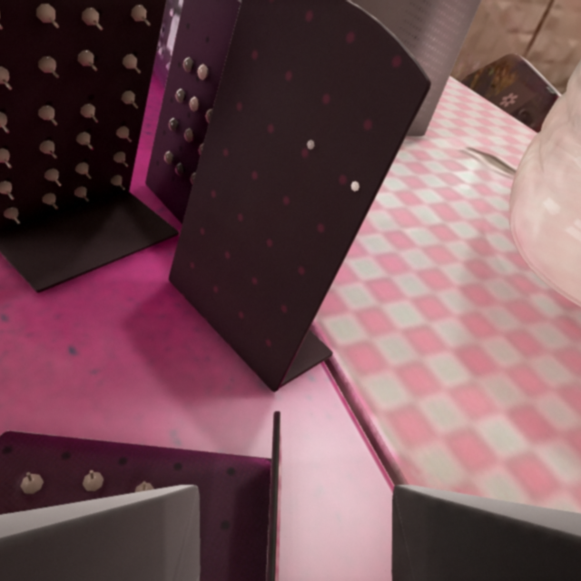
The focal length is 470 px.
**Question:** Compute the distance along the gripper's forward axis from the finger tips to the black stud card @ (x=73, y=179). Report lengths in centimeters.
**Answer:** Around 12.0 cm.

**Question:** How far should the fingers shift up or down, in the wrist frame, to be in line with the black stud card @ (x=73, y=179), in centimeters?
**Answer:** 7.1 cm up.

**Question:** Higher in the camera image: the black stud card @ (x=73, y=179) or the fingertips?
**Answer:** The black stud card @ (x=73, y=179).

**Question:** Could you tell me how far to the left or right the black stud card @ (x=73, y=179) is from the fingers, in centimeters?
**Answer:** 8.6 cm left.

